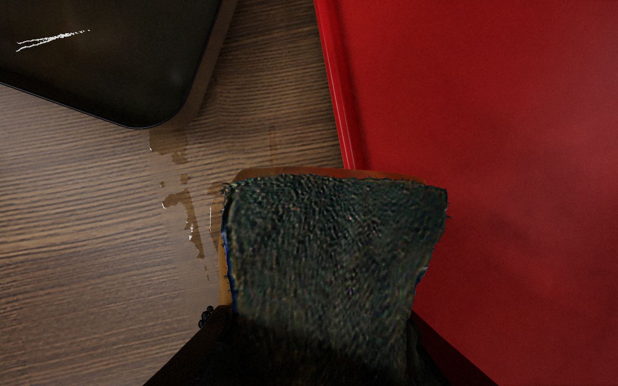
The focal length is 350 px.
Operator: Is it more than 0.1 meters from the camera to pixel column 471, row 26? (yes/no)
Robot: Yes.
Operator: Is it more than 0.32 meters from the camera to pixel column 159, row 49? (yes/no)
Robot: No.
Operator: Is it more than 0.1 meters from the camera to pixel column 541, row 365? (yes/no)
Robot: Yes.
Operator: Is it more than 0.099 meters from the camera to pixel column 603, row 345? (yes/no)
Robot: Yes.
